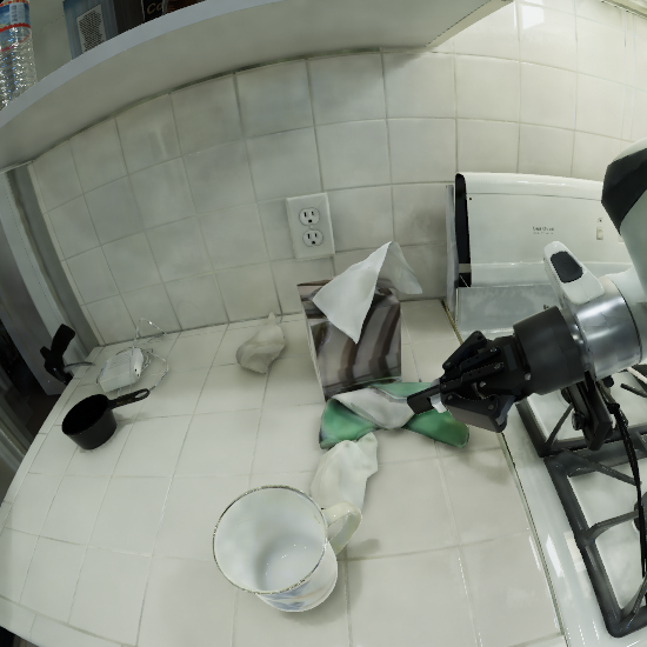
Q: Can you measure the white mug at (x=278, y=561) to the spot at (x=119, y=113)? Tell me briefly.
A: Roughly 69.5 cm.
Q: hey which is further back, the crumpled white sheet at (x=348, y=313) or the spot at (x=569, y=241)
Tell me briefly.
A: It would be the spot at (x=569, y=241).
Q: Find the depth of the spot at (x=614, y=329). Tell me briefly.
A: Maybe 22.0 cm.
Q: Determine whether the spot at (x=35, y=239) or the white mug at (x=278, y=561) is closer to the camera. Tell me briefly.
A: The white mug at (x=278, y=561) is nearer.
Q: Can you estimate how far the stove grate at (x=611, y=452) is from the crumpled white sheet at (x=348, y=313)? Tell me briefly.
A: They're about 36.4 cm apart.
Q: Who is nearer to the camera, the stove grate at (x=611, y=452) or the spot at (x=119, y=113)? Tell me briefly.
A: The stove grate at (x=611, y=452).
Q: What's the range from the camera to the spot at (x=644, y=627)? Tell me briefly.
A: Roughly 14.2 cm.
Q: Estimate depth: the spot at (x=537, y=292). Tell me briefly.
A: Roughly 54.0 cm from the viewpoint.
